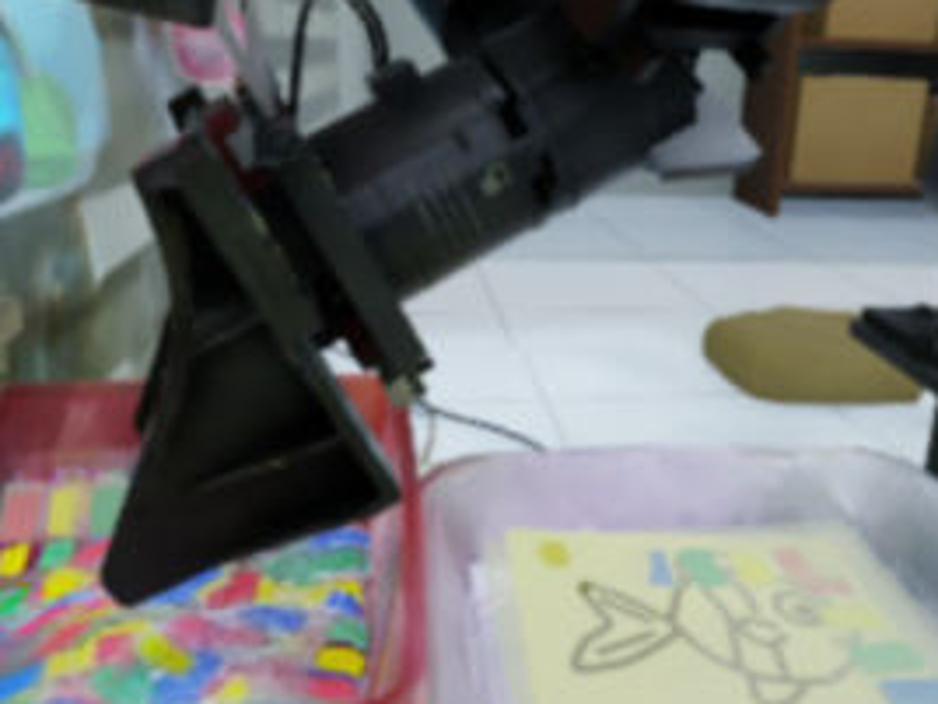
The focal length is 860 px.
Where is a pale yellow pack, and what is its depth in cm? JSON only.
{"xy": [761, 625], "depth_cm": 24.1}
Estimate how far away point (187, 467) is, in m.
0.21
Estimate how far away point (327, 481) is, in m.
0.23
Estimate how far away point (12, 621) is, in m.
0.28
